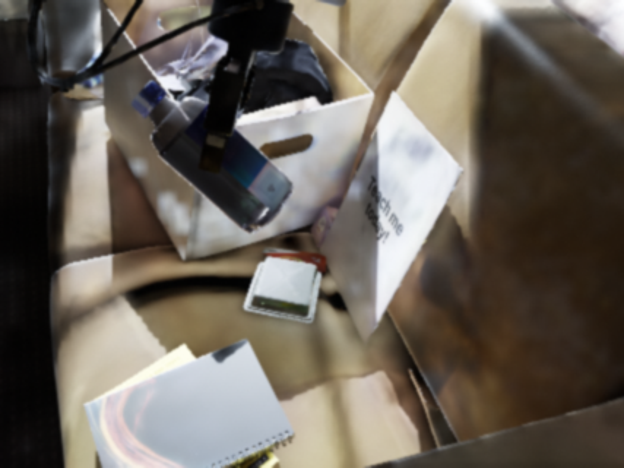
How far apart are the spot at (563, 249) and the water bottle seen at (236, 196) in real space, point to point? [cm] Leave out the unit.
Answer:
36.3
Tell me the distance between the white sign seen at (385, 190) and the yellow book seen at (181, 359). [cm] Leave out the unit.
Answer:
38.6
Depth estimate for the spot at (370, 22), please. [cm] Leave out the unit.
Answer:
112.1
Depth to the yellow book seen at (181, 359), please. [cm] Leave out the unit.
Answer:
87.3
